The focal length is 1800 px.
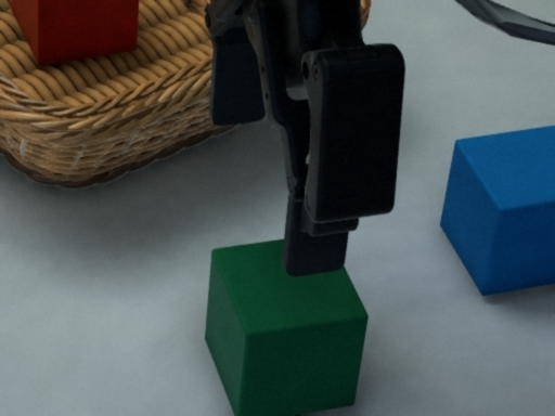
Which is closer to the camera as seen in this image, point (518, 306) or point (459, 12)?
point (518, 306)

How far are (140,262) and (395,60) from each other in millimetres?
241

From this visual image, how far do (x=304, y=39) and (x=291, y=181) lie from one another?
4.9cm

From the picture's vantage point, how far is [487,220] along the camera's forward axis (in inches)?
29.54

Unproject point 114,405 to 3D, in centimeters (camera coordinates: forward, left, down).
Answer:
(70.2, 6.4, 7.7)

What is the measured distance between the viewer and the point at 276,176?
82.1 cm

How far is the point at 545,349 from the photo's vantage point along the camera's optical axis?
74.8cm

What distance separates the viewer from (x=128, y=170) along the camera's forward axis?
808mm

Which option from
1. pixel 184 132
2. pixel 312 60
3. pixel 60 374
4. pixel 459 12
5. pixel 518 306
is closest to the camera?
pixel 312 60

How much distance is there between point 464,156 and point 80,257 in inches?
6.66

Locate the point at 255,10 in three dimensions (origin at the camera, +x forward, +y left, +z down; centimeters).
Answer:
(59.9, 0.7, -6.6)

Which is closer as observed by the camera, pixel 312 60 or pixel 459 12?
pixel 312 60

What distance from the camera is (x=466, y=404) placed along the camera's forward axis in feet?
2.36

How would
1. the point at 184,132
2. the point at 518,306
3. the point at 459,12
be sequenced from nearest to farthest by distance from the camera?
the point at 518,306
the point at 184,132
the point at 459,12

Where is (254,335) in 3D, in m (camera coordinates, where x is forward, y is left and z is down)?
(0.668, 0.009, 0.047)

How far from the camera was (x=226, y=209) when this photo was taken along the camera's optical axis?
2.623 feet

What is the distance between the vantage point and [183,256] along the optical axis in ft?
2.54

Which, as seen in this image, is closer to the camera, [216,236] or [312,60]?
[312,60]

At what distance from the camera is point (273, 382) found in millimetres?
689

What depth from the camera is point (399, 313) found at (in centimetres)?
75.7

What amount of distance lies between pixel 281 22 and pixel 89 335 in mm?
194

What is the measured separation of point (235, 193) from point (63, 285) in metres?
0.10

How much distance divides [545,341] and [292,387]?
122 millimetres
